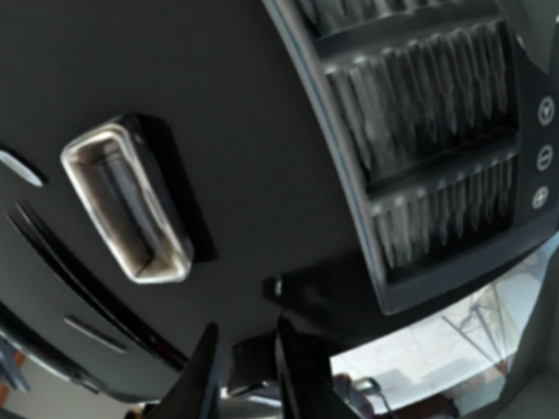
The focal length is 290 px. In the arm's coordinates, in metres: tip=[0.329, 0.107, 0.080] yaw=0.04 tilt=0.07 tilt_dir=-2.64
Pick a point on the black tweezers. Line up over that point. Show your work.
Black tweezers: pixel (71, 272)
Spot straight below the gripper: (251, 279)
Offset right in the image ~ -0.090 m
Offset up in the image ~ 0.003 m
Image right, in the arm's axes = (cos(yaw), sin(yaw)) = (cos(0.04), sin(0.04)) = (0.999, 0.040)
Image up, in the arm's axes = (-sin(yaw), cos(yaw)) = (-0.040, 0.999)
Move = offset right * image right + offset up * image up = -0.090 * (0.999, 0.040) + 0.003 * (-0.040, 0.999) = (-0.090, -0.001) m
Goal = tip + move = (0.329, 0.107) + (-0.090, -0.001) = (0.239, 0.106) m
Length of the move = sqrt((-0.090)**2 + (-0.001)**2) = 0.090 m
Already lined up (within 0.02 m)? 0.090 >= 0.02, so no
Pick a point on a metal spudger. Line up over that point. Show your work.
Metal spudger: pixel (20, 168)
Spot straight below the gripper: (251, 279)
Offset right in the image ~ -0.099 m
Offset up in the image ~ 0.059 m
Image right, in the arm's axes = (cos(yaw), sin(yaw)) = (cos(0.04), sin(0.04)) = (0.999, 0.040)
Image up, in the arm's axes = (-sin(yaw), cos(yaw)) = (-0.040, 0.999)
Move = offset right * image right + offset up * image up = -0.099 * (0.999, 0.040) + 0.059 * (-0.040, 0.999) = (-0.101, 0.055) m
Goal = tip + move = (0.329, 0.107) + (-0.101, 0.055) = (0.228, 0.162) m
Length of the move = sqrt((-0.101)**2 + 0.055**2) = 0.115 m
Already lined up (within 0.02 m)? 0.115 >= 0.02, so no
